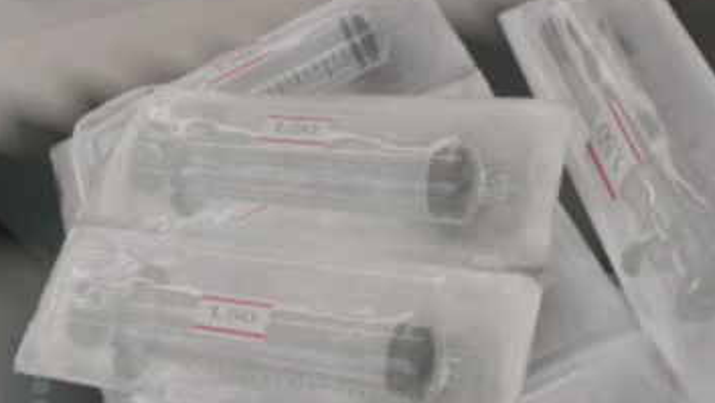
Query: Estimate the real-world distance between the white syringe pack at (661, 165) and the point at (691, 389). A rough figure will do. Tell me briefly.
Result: Looks like 6 cm.
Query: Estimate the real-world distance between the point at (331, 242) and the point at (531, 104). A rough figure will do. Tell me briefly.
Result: Looks like 7 cm.
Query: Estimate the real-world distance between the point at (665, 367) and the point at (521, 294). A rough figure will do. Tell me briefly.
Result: Looks like 4 cm.
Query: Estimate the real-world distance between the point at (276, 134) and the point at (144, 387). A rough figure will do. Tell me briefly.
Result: Looks like 8 cm.
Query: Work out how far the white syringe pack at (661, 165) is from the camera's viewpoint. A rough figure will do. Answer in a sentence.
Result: The depth is 29 cm.
